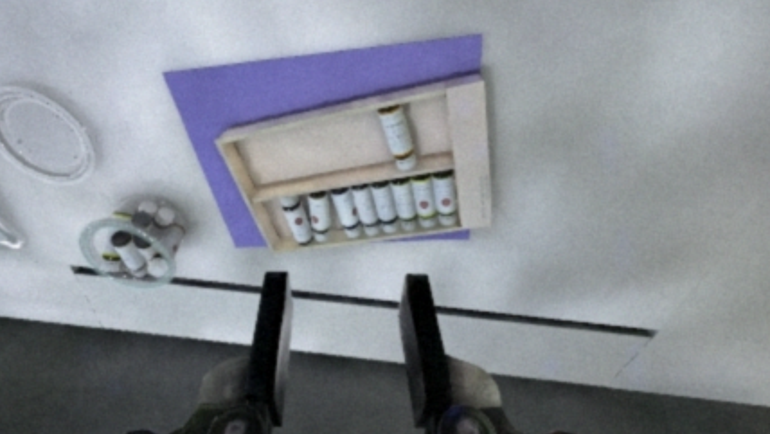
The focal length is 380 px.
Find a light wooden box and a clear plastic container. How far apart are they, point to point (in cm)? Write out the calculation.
Light wooden box: pixel (285, 171), depth ≈ 47.1 cm
Clear plastic container: pixel (155, 229), depth ≈ 48.2 cm
Difference in the image plane ≈ 18.0 cm
Depth difference = 48.2 - 47.1 = 1.1 cm
Distance = √(difference in the image plane² + depth difference²) = √(18.0² + 1.1²) = 18.0 cm
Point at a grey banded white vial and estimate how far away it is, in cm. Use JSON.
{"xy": [126, 244], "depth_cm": 47.6}
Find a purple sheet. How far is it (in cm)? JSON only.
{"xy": [346, 72], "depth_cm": 39.1}
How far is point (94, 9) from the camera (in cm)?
38.0
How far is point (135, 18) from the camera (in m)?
0.38
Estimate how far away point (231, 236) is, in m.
0.55
